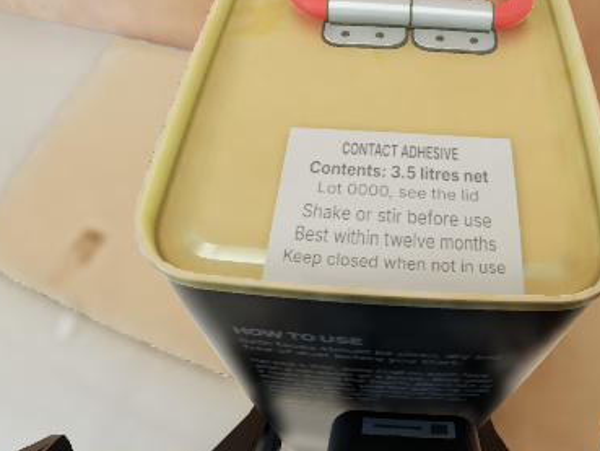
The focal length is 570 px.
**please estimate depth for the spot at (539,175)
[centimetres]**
10.2 centimetres

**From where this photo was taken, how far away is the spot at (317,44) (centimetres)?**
12.6 centimetres

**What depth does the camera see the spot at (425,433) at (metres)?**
0.145 metres

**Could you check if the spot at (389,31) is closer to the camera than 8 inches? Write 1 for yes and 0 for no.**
1

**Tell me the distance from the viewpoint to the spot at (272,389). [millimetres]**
150 millimetres

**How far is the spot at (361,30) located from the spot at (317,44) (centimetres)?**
1.1 centimetres

